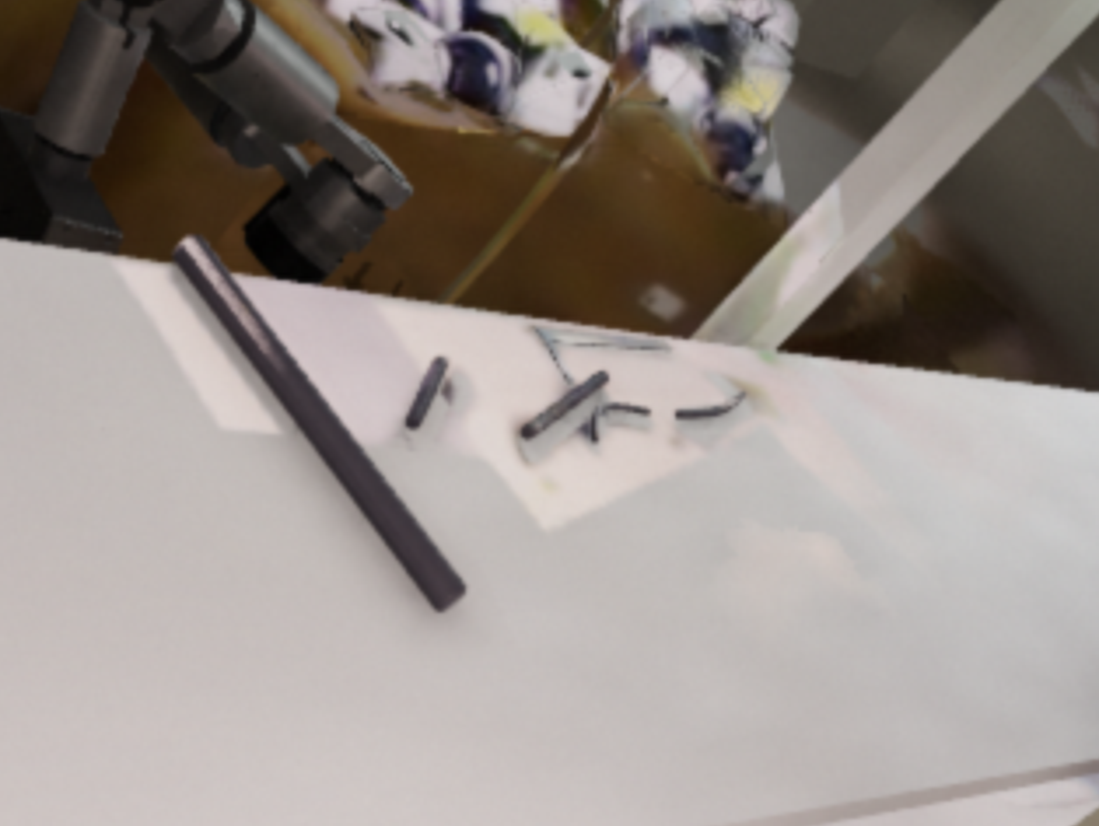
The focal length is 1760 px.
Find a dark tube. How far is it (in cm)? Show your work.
Pixel: (243, 327)
Opposite edges: (182, 238), (455, 604)
Apparent span = √((455 - 182)² + (604 - 238)²) = 457 px
Actual span ≈ 23.0 cm
Distance from the camera = focal length · actual span / apparent span = 1760 · 23.0 / 457 = 88.6 cm
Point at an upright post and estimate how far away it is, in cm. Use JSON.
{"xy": [890, 180], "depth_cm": 112.2}
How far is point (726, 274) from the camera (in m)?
2.885
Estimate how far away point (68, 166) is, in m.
1.055
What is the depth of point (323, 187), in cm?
124.5
